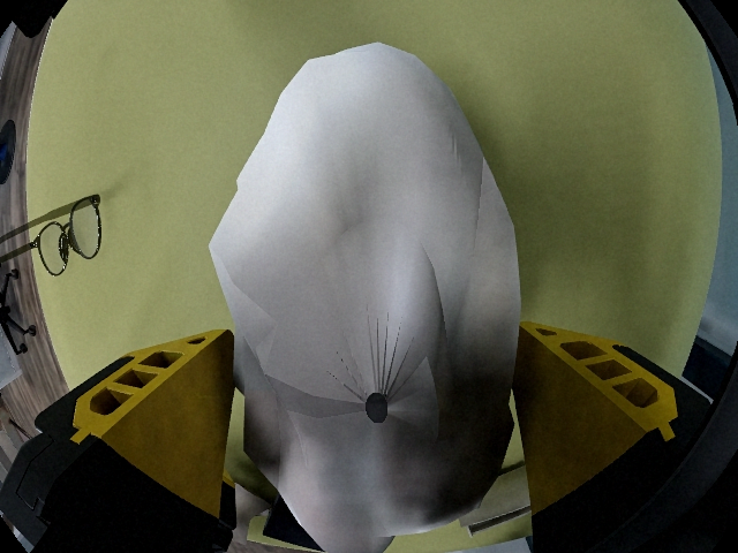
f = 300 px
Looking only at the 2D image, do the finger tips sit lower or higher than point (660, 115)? lower
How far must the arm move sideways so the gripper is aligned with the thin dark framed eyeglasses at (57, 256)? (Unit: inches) left 12.1 inches
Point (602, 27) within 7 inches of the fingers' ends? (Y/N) N
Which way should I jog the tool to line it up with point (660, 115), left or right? right
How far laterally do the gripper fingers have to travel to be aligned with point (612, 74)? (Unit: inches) right 7.6 inches
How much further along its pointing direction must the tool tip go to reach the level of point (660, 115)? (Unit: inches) approx. 5.2 inches
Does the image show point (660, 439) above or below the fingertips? below
